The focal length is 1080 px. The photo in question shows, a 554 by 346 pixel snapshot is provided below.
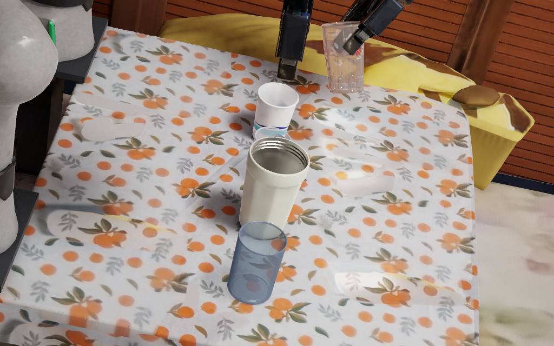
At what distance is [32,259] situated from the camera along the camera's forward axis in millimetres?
1464

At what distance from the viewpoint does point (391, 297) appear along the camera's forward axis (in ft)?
5.095

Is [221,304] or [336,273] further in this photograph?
[336,273]

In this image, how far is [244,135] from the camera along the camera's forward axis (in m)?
1.781

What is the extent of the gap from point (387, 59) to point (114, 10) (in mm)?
646

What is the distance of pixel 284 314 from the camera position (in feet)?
4.861

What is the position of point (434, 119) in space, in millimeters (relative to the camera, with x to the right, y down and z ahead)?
(282, -96, 1938)

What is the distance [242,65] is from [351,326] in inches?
24.79

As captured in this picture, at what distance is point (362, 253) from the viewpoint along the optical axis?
1615 mm

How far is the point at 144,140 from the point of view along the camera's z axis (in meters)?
1.716

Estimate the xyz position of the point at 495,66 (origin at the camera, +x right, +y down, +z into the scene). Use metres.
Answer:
(0.483, -0.235, 2.392)

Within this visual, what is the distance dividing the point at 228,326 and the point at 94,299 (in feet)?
0.589

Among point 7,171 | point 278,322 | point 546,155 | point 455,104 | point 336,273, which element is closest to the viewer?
point 7,171

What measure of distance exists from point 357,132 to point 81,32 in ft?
1.625

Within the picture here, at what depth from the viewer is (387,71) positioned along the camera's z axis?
2159mm

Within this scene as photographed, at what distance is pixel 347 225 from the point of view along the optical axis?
1658mm

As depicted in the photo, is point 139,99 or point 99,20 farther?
point 99,20
